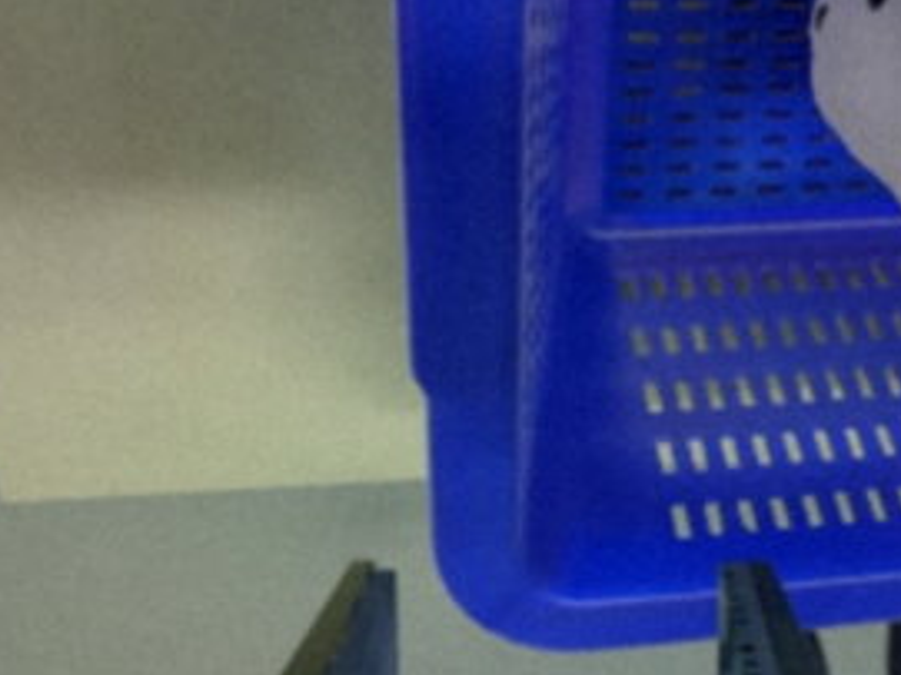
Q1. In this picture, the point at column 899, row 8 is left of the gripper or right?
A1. right

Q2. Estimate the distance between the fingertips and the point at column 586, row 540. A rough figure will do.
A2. ~10 centimeters

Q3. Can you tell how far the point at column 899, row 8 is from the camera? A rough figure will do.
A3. ~23 centimeters

